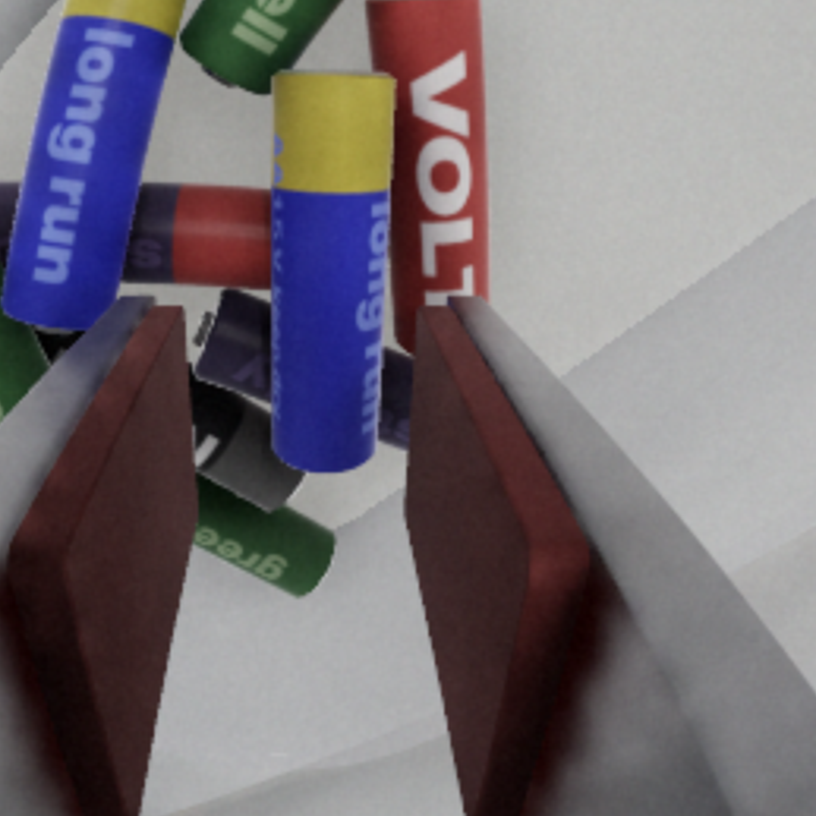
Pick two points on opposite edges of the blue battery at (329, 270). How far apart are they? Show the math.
True size: about 1.3 cm
Endpoints: (271, 270), (386, 270)
Size in pixels = 386 - 271 = 115 px
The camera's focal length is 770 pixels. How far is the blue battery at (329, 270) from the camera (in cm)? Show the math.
Depth = focal length * true size / size in pixels = 770 * 1.3 / 115 = 8.7 cm
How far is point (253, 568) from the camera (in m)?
0.128
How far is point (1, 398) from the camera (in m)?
0.089
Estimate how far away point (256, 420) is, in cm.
11.4
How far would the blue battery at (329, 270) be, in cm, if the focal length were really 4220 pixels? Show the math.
Depth = focal length * true size / size in pixels = 4220 * 1.3 / 115 = 47.7 cm
